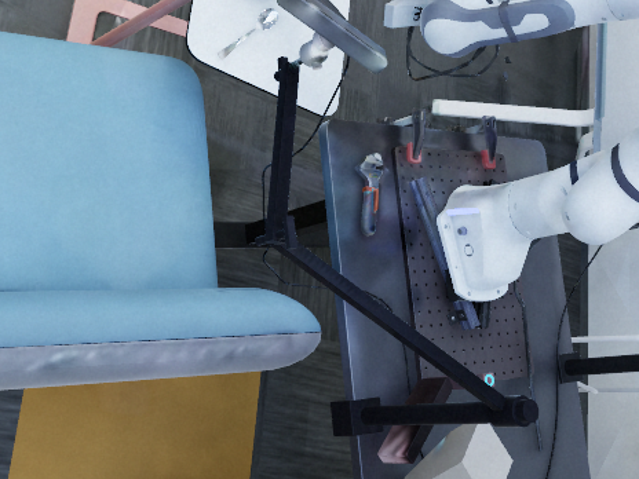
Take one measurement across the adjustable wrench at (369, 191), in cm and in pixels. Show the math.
Actual size ≈ 14.9 cm
Edges: (369, 155), (369, 235)
Size in pixels = 235 - 155 = 80 px
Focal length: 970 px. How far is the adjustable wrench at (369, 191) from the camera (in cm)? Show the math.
Depth = focal length * actual size / size in pixels = 970 * 14.9 / 80 = 180.7 cm
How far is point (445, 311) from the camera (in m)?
1.829
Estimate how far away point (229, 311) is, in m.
1.556
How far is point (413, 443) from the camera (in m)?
1.639
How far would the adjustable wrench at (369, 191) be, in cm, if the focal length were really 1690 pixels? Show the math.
Depth = focal length * actual size / size in pixels = 1690 * 14.9 / 80 = 314.8 cm
